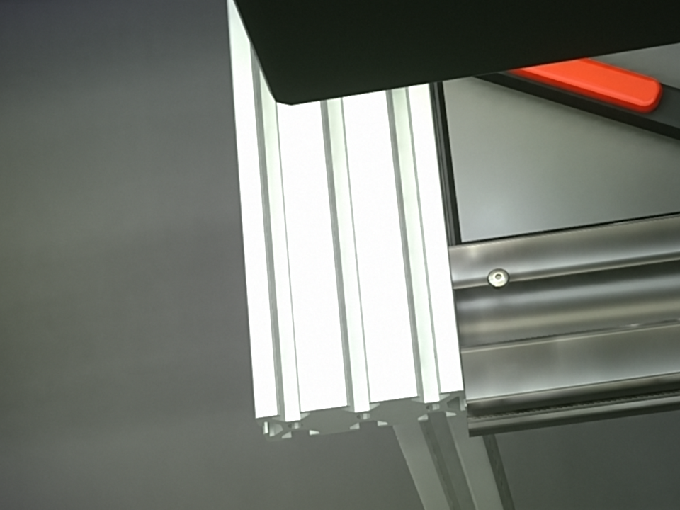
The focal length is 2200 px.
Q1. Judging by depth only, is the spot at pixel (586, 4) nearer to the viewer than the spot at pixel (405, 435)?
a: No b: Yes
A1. b

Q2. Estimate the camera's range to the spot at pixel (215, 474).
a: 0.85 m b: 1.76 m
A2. b

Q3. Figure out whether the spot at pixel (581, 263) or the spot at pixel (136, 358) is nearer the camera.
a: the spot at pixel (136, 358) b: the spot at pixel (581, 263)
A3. b

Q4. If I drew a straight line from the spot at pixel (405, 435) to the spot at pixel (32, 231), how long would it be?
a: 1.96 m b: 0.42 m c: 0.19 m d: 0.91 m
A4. d

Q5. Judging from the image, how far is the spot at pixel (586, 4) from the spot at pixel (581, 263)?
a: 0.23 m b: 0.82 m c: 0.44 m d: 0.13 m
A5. c

